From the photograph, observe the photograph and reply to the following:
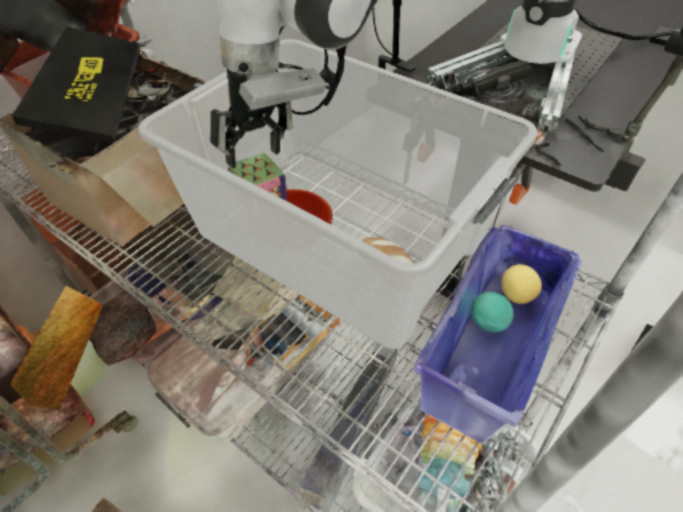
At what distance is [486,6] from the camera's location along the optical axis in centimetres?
157.9

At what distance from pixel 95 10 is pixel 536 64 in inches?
42.58

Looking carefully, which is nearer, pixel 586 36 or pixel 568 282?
pixel 568 282

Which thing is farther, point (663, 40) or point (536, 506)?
point (663, 40)

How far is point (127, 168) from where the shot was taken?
0.848 metres

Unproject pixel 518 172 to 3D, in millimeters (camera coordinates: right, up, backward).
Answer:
(396, 187, -1105)

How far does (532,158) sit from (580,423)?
0.849 m

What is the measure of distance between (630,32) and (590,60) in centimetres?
25.4

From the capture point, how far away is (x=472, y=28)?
4.846ft

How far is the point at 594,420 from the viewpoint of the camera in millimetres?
315

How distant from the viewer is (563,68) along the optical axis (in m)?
1.243

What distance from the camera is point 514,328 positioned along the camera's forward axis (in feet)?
2.720

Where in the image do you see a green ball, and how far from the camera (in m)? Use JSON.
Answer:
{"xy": [484, 308], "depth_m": 0.796}

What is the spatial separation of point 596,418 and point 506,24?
1.464m

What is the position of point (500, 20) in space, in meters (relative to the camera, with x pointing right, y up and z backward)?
(0.487, 0.719, -1.509)

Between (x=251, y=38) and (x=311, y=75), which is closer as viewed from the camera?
(x=251, y=38)

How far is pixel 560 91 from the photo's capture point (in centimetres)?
115.1

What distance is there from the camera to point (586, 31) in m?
1.431

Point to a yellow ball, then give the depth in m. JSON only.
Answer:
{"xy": [527, 290], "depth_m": 0.816}
